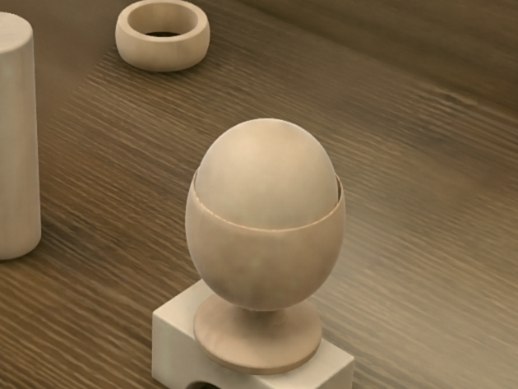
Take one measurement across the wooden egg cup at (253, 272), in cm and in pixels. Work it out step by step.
Actual size ≈ 4.0 cm
Opposite edges: (196, 270), (329, 275)
Apparent size = √((329 − 196)² + (275 − 270)²) = 133 px
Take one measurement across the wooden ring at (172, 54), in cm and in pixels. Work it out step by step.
Actual size ≈ 4.2 cm
Opposite edges: (115, 34), (209, 34)
Apparent size = 209 − 115 = 94 px
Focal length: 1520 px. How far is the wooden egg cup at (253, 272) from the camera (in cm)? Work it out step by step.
Depth = focal length × actual size ÷ apparent size = 1520 × 4.0 ÷ 133 = 45.7 cm
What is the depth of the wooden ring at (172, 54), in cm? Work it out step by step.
Depth = focal length × actual size ÷ apparent size = 1520 × 4.2 ÷ 94 = 67.9 cm
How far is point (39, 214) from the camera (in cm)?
57.1
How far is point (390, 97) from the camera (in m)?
0.66
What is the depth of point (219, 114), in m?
0.65
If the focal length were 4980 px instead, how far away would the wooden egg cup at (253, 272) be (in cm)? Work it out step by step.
Depth = focal length × actual size ÷ apparent size = 4980 × 4.0 ÷ 133 = 149.8 cm
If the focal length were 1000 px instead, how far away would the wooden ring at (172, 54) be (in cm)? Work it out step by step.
Depth = focal length × actual size ÷ apparent size = 1000 × 4.2 ÷ 94 = 44.7 cm
